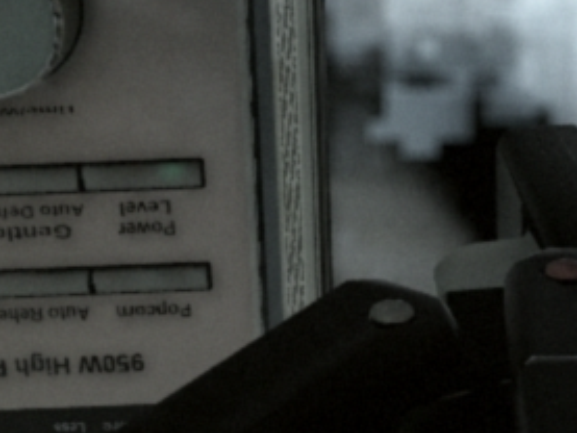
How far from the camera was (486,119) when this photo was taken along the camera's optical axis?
0.550 feet

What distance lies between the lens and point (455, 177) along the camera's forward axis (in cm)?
17.0

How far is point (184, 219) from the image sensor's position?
0.805 ft

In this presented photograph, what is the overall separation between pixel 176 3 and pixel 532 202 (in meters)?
0.10

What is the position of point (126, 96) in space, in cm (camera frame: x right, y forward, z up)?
(-3.0, 23.6, 2.2)

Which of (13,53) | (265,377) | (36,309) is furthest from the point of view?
(36,309)

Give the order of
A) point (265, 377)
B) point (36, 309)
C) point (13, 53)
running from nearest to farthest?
point (265, 377) < point (13, 53) < point (36, 309)

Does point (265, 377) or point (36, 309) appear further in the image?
point (36, 309)

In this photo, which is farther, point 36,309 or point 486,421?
point 36,309

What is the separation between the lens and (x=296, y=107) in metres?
0.18

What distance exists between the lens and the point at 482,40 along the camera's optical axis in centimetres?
16.3

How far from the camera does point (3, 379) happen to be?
258 millimetres

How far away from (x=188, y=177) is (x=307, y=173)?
0.07m

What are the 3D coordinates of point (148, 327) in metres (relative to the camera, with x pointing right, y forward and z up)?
(-0.027, 0.254, -0.022)

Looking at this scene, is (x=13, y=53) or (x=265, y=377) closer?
(x=265, y=377)

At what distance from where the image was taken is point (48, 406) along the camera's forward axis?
10.26 inches

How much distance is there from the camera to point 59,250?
247mm

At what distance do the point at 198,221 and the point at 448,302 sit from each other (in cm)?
11.9

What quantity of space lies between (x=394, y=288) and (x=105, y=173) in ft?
0.41

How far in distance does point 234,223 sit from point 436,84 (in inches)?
3.48

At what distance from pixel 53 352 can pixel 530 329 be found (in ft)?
0.51

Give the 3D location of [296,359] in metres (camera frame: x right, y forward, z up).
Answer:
(0.001, 0.114, -0.013)

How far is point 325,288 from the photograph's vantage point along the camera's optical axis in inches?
6.86
